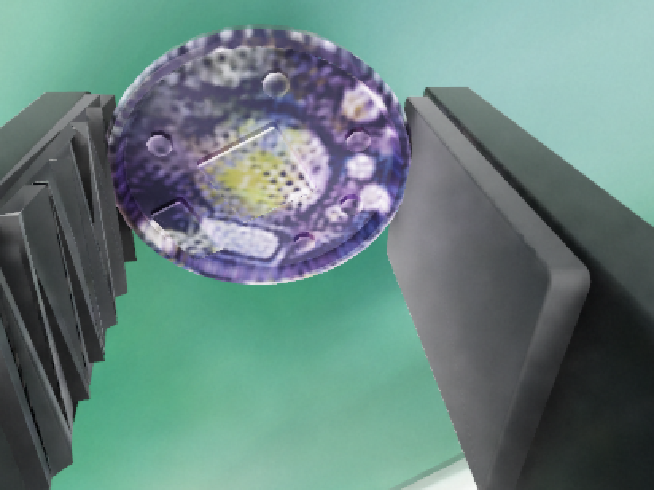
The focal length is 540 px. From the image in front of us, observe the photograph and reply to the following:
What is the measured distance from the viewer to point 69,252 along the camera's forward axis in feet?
0.18

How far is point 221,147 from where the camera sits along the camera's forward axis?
74 mm

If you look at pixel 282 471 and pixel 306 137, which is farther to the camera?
pixel 282 471

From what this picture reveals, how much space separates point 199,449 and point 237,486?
0.128 ft

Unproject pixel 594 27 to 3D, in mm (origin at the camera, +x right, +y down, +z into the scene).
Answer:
(67, -55, 144)

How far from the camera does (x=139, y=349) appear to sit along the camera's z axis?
0.20 meters

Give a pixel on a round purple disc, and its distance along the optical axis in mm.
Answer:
(202, 177), 77 mm

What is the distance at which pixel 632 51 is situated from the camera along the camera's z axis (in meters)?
0.15

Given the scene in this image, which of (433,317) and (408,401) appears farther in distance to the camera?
(408,401)

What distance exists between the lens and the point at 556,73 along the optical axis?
15.1cm

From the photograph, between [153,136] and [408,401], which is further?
[408,401]

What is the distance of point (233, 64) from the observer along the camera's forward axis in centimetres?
6.6

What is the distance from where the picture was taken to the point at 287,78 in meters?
0.07

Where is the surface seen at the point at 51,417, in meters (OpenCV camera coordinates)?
(-0.027, 0.017, 0.051)

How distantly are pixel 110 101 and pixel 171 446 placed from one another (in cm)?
21.1

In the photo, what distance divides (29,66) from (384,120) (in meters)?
0.11

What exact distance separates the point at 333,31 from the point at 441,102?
0.07m

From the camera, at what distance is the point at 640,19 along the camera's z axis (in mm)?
145
